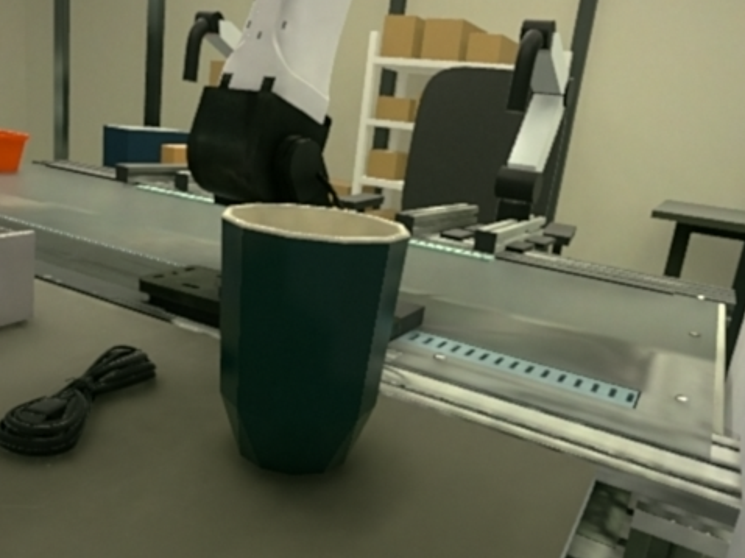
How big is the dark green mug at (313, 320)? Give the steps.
Actual size ~ 12.9 cm
Opposite edges: (310, 473), (316, 207)
Apparent size = sqrt((316 - 310)**2 + (473 - 207)**2) = 266 px
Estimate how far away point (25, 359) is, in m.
0.388
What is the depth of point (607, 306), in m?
0.670
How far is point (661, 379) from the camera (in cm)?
47.1
